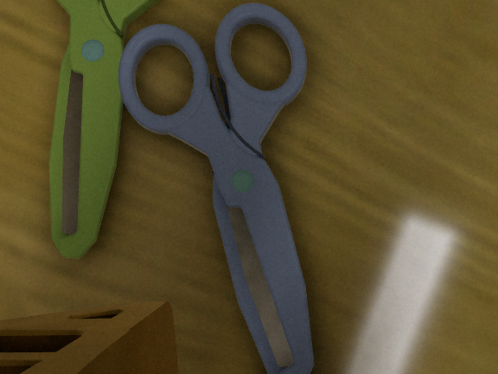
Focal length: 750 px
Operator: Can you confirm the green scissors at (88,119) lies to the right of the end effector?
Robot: nope
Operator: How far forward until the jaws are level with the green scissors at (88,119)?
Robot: 15.4 centimetres
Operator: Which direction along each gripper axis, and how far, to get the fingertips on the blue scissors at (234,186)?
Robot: left: 3.5 centimetres; down: 3.8 centimetres; forward: 14.4 centimetres
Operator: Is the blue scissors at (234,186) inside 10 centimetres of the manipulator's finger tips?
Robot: nope
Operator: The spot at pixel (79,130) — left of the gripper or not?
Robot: yep
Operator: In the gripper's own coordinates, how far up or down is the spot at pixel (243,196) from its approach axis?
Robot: down: 4.1 centimetres
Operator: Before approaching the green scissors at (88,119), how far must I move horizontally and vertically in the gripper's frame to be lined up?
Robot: left: 8.3 centimetres; down: 1.8 centimetres
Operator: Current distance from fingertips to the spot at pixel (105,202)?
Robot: 16.6 centimetres
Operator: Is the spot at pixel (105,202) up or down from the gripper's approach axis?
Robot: down
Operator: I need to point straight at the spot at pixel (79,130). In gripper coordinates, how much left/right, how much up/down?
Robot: left: 8.7 centimetres; down: 2.2 centimetres
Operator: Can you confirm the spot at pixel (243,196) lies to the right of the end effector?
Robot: nope
